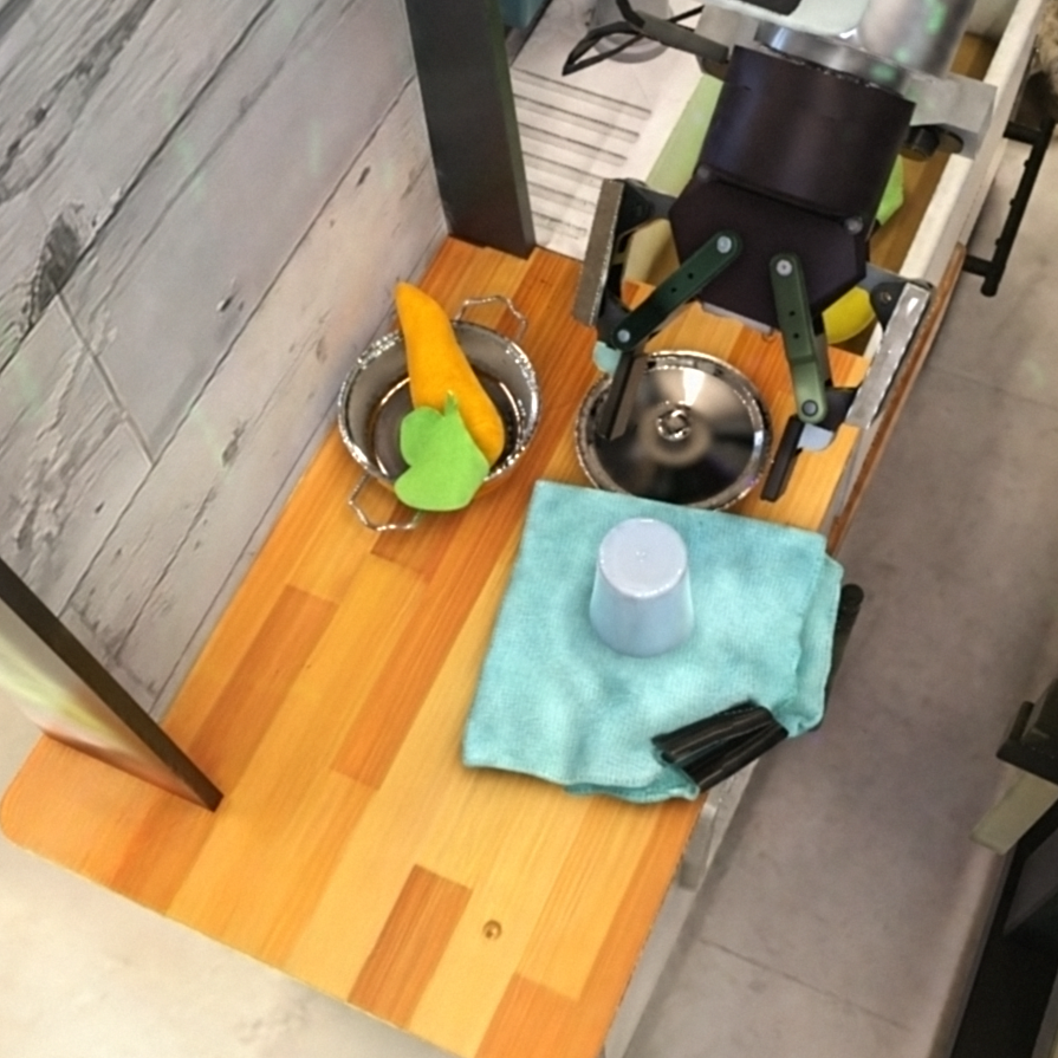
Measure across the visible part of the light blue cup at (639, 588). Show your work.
Real size ≈ 4.3 cm
Opposite edges: (593, 588), (690, 588)
Apparent size = 690 - 593 = 97 px
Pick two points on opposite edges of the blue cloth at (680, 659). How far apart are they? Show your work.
Real size ≈ 15.5 cm
Opposite edges: (495, 625), (824, 686)
Apparent size = √((824 - 495)² + (686 - 625)²) = 335 px
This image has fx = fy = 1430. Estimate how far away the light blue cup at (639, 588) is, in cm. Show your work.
Depth = focal length · real size / apparent size = 1430 · 4.3 / 97 = 63.4 cm
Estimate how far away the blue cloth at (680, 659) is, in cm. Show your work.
Depth = focal length · real size / apparent size = 1430 · 15.5 / 335 = 66.2 cm
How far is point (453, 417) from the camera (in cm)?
65.4
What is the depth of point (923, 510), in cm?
133.8
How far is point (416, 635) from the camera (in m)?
0.679
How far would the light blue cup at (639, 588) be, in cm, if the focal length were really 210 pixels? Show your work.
Depth = focal length · real size / apparent size = 210 · 4.3 / 97 = 9.3 cm
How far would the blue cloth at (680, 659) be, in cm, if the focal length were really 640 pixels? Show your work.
Depth = focal length · real size / apparent size = 640 · 15.5 / 335 = 29.6 cm
